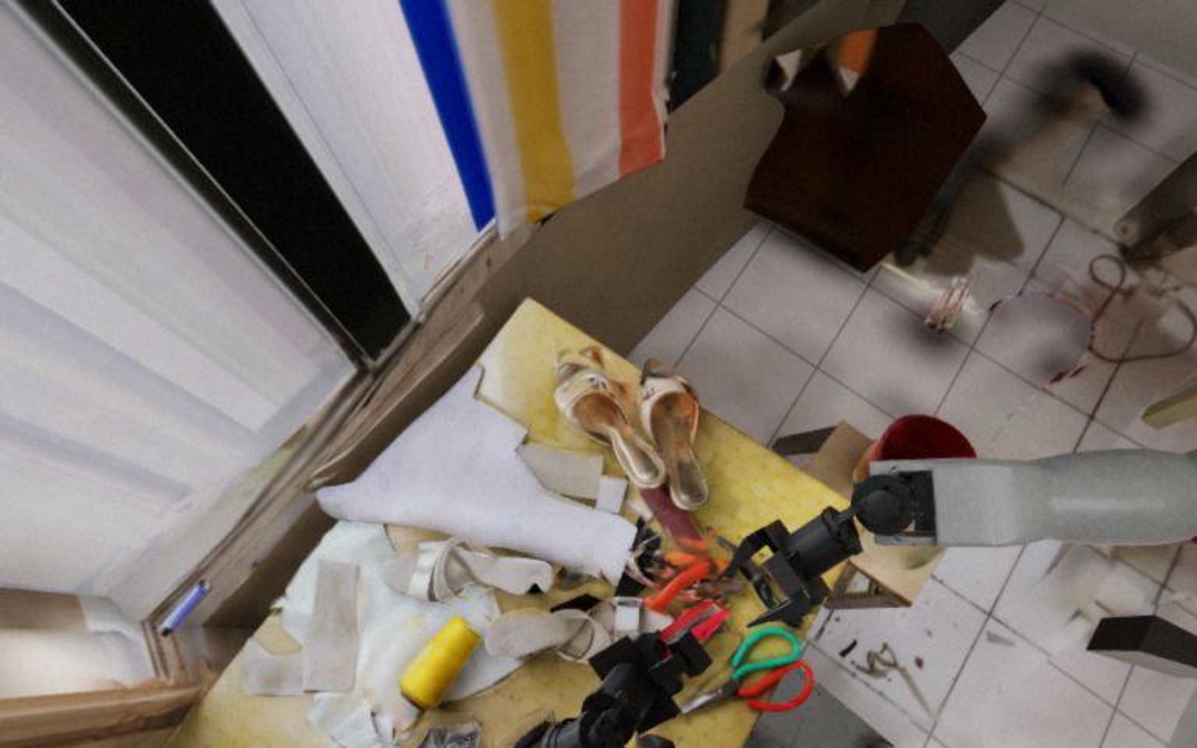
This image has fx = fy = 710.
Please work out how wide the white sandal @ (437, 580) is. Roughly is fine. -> That'd be about 4 inches.
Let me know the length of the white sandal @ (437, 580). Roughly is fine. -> Looks like 10 inches.
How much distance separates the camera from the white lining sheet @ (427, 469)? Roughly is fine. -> It's 45 inches away.
